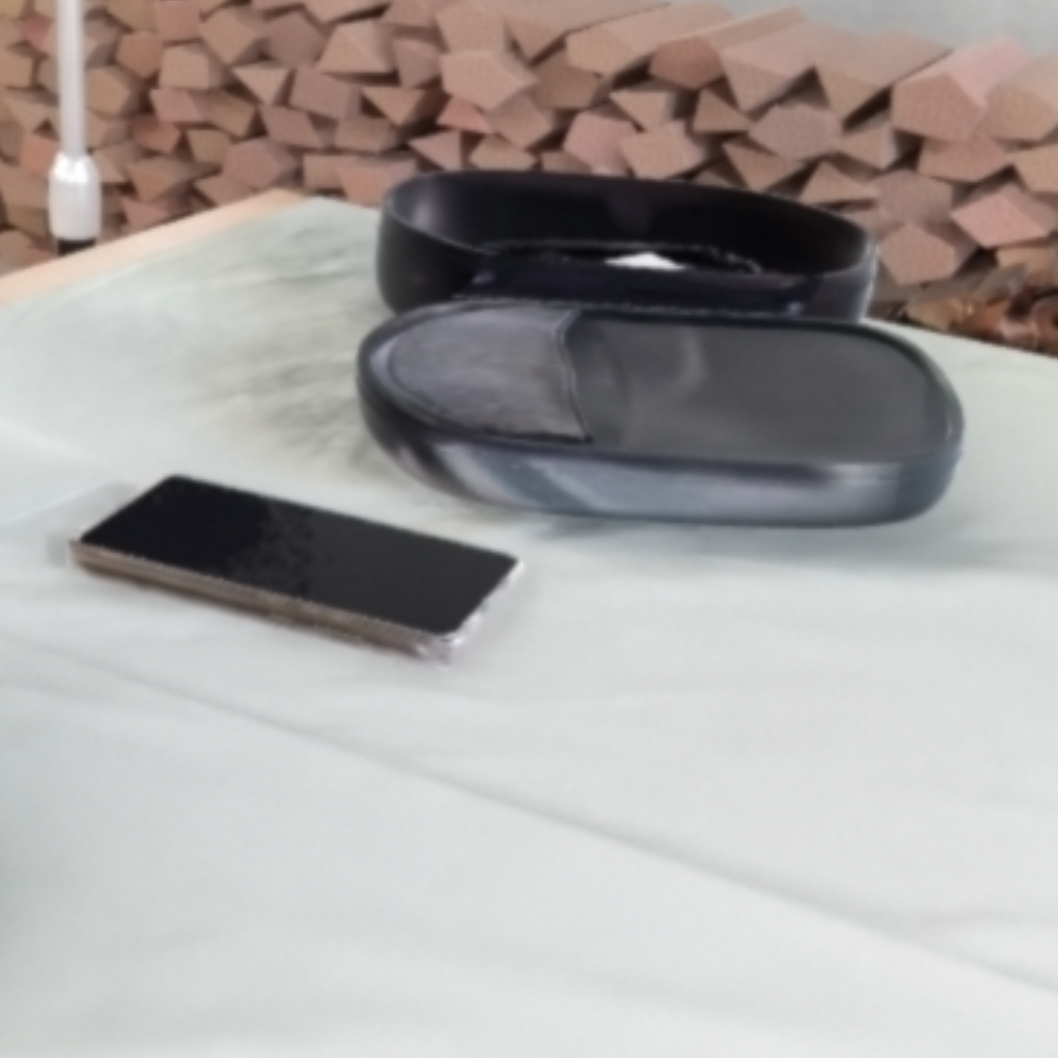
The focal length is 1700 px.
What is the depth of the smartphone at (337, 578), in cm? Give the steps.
True size ≈ 17.0 cm
Edge pixels: (95, 520), (499, 617)
Size in the image = √((499 − 95)² + (617 − 520)²) = 415 px
Depth = focal length × true size ÷ size in the image = 1700 × 17.0 ÷ 415 = 69.6 cm
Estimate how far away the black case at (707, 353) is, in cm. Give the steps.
True size ≈ 29.6 cm
Edge pixels: (370, 329), (942, 370)
Size in the image = √((942 − 370)² + (370 − 329)²) = 573 px
Depth = focal length × true size ÷ size in the image = 1700 × 29.6 ÷ 573 = 87.8 cm
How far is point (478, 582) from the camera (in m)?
0.666
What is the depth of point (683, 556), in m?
0.735
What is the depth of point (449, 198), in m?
1.087
